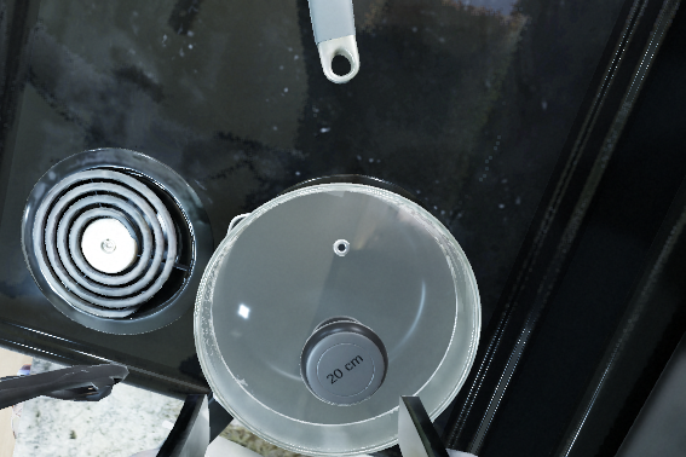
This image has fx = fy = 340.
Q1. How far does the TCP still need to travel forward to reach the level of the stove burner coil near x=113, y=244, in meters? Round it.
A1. Roughly 0.20 m.

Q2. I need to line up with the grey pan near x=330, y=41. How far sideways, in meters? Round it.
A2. Something like 0.02 m right.

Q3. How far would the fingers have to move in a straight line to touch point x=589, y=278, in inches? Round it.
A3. 12 in.

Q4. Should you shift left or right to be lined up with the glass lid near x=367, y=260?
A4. Right!

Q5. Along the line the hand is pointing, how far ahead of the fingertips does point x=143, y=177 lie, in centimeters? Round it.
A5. 22 cm ahead.

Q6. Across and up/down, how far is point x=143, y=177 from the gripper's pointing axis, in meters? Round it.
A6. Move 0.16 m left and 0.10 m up.

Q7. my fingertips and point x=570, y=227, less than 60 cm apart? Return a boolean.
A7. true

